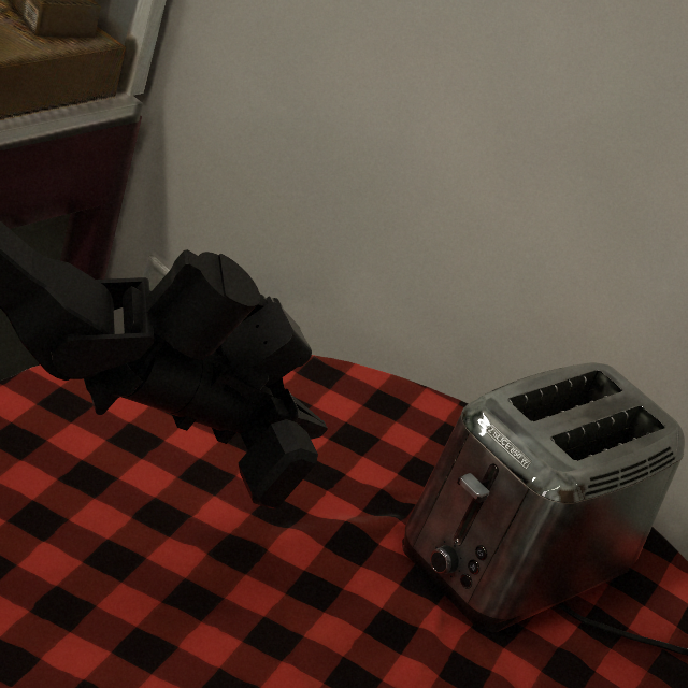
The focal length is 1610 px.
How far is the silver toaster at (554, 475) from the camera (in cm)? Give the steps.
Actual span ~ 29.0 cm
Opposite edges: (479, 627), (609, 365)
Apparent span = sqrt((609 - 479)**2 + (627 - 365)**2) = 292 px
Depth = focal length * actual span / apparent span = 1610 * 29.0 / 292 = 159.9 cm
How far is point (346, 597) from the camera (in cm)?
151.2
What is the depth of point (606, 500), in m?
1.480
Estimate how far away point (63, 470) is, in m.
1.546
